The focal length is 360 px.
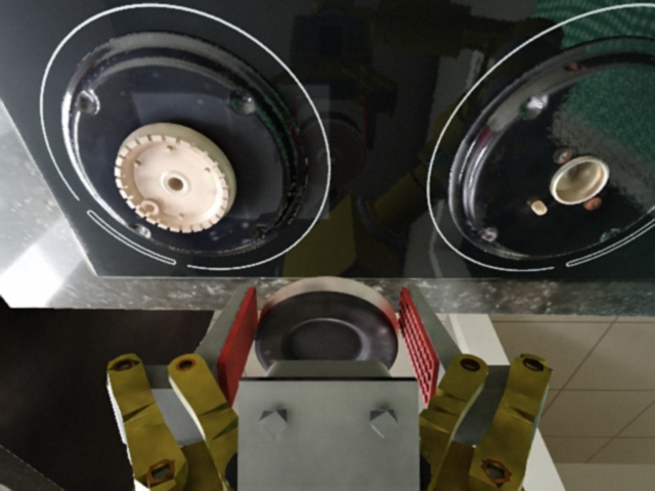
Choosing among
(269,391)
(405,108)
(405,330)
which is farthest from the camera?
(405,108)

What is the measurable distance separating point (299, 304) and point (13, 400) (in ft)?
2.167

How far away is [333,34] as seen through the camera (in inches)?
7.70

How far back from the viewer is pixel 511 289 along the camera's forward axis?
323mm

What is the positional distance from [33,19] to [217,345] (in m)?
0.207

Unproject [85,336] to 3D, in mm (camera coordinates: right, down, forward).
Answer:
(-478, 179, 705)

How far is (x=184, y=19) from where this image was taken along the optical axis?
7.55 inches

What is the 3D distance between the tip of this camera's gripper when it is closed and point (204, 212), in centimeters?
11.1

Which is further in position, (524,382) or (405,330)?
(405,330)

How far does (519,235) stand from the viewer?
0.263 metres

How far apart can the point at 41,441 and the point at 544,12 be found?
0.872 meters

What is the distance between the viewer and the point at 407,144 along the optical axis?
0.769ft

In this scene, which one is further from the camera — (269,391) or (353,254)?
(353,254)

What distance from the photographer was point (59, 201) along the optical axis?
0.866 ft

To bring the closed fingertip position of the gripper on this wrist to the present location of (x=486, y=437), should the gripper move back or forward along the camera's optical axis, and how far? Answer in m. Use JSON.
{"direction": "back", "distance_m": 0.095}

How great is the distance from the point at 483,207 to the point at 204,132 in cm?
19.0

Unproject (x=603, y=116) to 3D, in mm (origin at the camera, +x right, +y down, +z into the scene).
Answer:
(161, -75, 208)

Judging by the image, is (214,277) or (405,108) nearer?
(405,108)

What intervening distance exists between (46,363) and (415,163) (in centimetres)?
70.8

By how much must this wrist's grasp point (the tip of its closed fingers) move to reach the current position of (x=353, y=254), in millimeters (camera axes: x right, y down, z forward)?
(21, -20, 110)

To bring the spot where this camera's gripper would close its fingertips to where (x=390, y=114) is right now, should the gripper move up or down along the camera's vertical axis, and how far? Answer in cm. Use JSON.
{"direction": "up", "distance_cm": 10.9}

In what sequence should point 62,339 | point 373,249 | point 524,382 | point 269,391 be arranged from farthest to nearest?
point 62,339 > point 373,249 > point 524,382 > point 269,391

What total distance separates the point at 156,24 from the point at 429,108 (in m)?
0.162

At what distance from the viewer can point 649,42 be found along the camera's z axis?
0.194 metres

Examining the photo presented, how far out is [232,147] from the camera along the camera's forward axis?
222mm

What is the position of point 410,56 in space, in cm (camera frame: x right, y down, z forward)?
(4.7, -10.7, 20.2)

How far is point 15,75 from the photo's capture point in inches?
8.26
